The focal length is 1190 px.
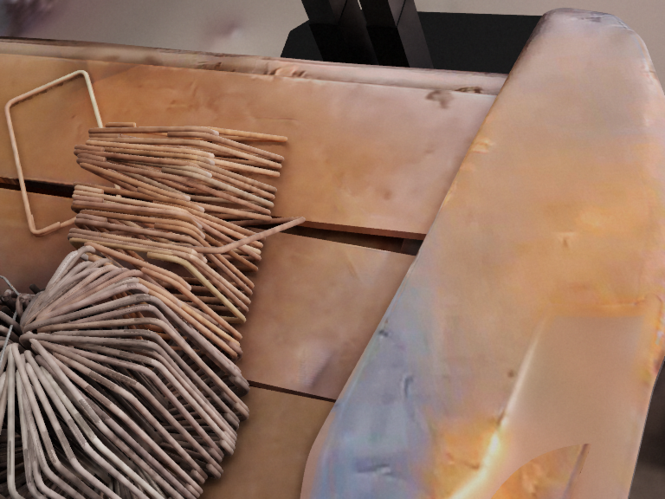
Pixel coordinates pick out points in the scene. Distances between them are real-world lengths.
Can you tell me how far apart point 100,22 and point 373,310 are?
1996 millimetres

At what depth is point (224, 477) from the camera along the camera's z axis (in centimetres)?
100.4

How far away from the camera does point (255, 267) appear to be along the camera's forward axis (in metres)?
1.09

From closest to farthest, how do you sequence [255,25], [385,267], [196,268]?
[196,268] → [385,267] → [255,25]

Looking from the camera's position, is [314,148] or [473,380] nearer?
[473,380]

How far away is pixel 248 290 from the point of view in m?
1.07

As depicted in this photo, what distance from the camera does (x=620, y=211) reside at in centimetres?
102.1

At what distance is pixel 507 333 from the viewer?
989 mm

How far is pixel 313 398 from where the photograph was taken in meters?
1.02

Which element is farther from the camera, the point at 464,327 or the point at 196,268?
the point at 464,327

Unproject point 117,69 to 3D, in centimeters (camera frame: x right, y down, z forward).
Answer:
(-23.6, -19.7, 129.7)

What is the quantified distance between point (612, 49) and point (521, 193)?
0.17 meters

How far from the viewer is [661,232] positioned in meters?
1.00

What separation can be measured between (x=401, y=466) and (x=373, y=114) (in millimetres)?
378

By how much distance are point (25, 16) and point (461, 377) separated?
2253mm

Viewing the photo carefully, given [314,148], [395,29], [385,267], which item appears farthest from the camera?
[395,29]

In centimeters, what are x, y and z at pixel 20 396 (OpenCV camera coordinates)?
(-22.9, 10.8, 86.9)

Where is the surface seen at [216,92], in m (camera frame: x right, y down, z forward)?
(-0.121, -0.165, 1.241)

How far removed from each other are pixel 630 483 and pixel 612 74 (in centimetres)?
39.1

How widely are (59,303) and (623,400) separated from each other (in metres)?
0.45

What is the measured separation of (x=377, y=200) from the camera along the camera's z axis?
1.11 metres

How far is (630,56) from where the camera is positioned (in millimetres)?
1099

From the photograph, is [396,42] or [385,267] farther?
[396,42]
